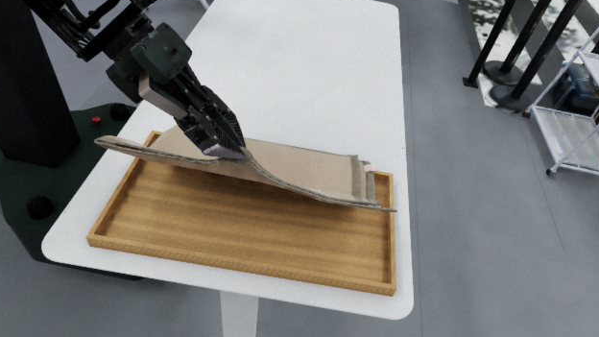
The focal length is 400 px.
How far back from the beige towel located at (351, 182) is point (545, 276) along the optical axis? 93.2 centimetres.
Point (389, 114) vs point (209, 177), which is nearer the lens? Point (209, 177).
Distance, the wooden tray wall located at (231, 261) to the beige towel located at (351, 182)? 25.3 centimetres.
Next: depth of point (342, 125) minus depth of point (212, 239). 26.1 centimetres.
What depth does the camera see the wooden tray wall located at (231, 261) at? 63.4 centimetres.
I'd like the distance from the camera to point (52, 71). 124.8 centimetres.
